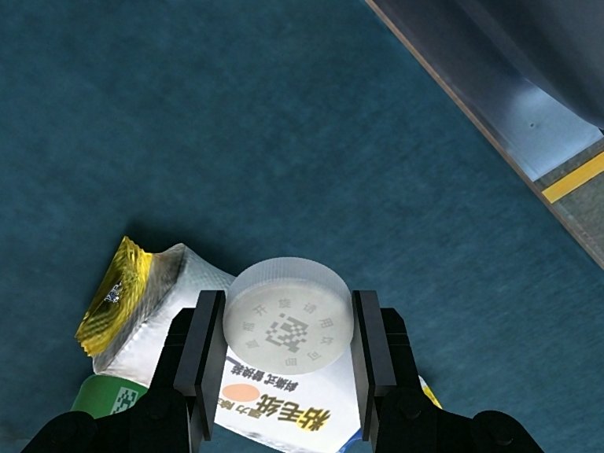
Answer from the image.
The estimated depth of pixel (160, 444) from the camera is 10 centimeters.
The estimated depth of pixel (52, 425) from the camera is 10 centimeters.
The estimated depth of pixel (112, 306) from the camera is 32 centimeters.
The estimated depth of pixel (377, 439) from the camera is 10 centimeters.
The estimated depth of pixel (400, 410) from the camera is 10 centimeters.
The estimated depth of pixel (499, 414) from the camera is 10 centimeters.
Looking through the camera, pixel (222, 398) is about 31 centimeters away.
